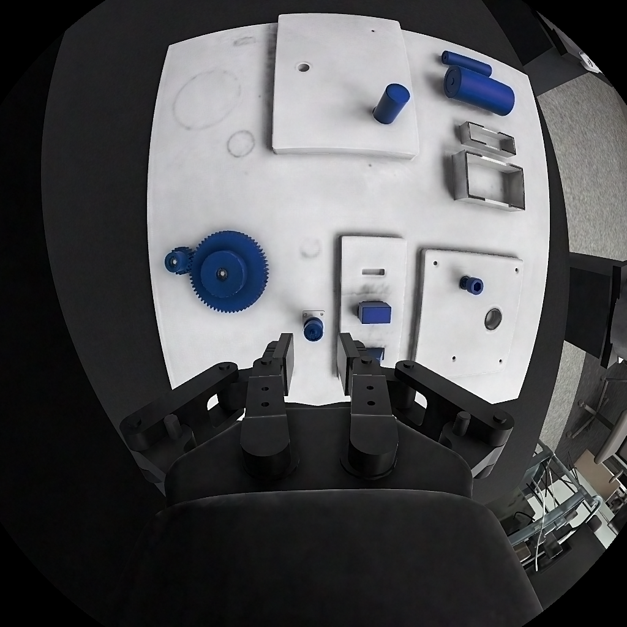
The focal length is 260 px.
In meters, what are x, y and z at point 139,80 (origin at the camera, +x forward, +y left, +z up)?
(0.141, 0.175, 0.235)

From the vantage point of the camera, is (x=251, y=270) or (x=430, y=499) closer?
(x=430, y=499)

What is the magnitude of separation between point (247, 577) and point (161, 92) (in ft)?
0.95

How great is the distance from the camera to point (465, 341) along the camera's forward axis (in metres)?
0.20

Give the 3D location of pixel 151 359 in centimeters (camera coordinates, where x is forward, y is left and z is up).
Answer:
(22.1, 16.1, -4.6)

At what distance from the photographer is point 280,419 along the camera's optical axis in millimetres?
64

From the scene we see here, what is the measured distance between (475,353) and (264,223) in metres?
0.21

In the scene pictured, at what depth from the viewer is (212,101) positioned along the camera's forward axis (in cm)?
15.2

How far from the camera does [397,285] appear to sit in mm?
187

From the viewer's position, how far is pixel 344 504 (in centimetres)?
2.3

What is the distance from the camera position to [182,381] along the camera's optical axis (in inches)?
8.66

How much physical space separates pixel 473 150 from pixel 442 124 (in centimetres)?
3.5

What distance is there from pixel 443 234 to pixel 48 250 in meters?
0.42

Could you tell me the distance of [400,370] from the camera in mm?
104

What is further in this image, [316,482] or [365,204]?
[365,204]

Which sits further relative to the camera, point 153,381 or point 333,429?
point 153,381

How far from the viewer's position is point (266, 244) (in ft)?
0.61
